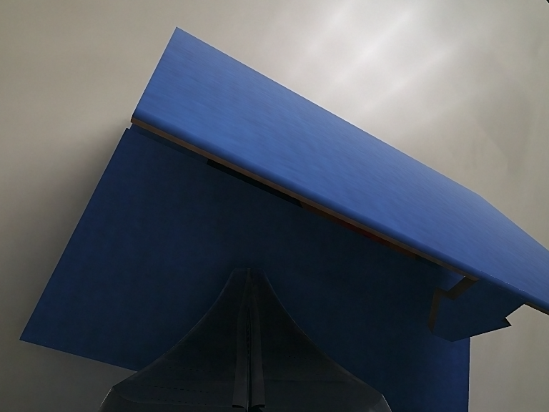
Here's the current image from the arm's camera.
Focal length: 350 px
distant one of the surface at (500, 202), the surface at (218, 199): the surface at (500, 202)
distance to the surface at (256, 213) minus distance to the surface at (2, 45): -0.030 metres
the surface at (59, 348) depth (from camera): 0.096 metres
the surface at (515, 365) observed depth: 0.269 metres
